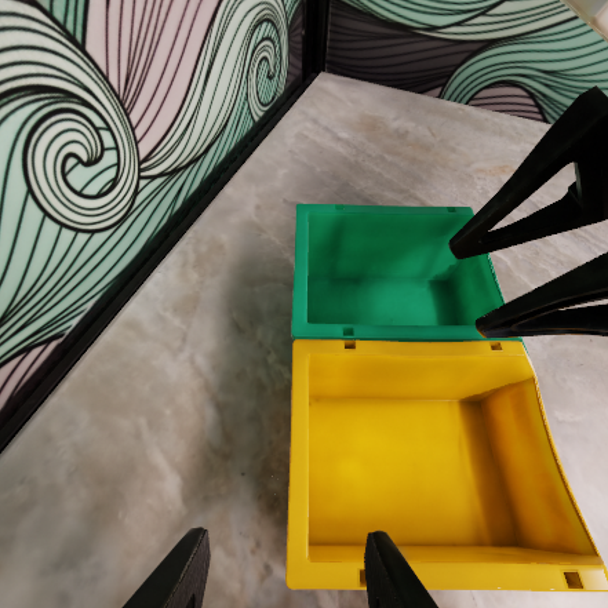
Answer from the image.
Compared to point column 349, row 588, how much farther from the lens is point column 519, row 433? Give it in m. A rough figure will do. Return JSON.
Answer: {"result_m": 0.08}
Compared to the yellow bin at column 388, row 410, how much farther from the lens is point column 375, row 13? Give it in m. A rough figure will do. Return JSON.
Answer: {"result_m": 0.31}
Compared to point column 570, row 240, how much farther from the lens is point column 521, row 54? Give it in m. A rough figure will do. Return JSON.
Answer: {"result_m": 0.16}
